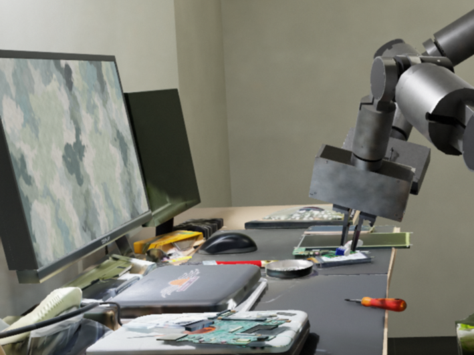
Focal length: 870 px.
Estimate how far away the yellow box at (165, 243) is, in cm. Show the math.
Real size ≈ 14.8 cm
Edge pixels: (134, 252), (202, 234)
Size in pixels = √((202 - 134)² + (252 - 234)²) = 70 px
Depth = focal length × real size / size in pixels = 870 × 14.8 / 70 = 183.9 cm
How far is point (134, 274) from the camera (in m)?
1.54
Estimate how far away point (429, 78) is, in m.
1.09
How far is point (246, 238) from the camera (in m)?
1.84
